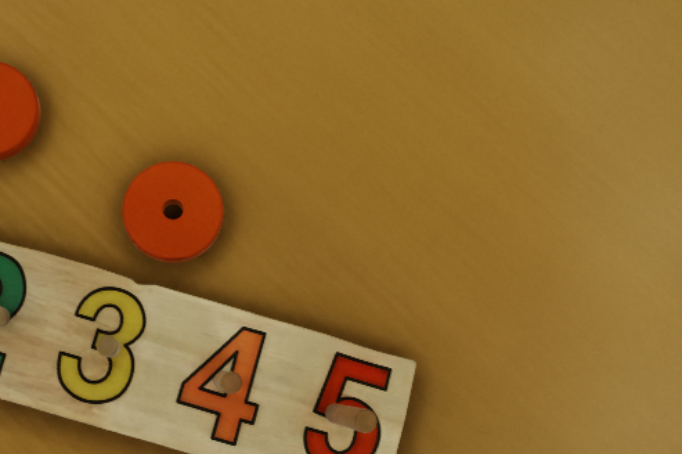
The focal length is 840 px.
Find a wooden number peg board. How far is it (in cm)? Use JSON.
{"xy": [267, 370], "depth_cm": 30.1}
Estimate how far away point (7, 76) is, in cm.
31.6
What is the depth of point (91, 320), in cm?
29.9
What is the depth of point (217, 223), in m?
0.312
